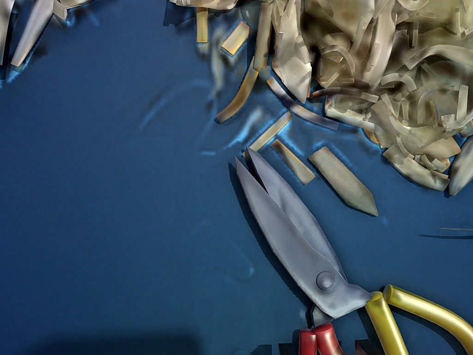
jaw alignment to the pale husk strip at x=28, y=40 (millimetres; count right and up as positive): [-171, +178]
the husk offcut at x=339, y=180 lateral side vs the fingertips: right
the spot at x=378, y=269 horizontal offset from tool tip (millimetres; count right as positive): +38
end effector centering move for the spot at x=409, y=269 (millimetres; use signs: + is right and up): [+56, +42]
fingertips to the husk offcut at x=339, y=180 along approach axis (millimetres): 20
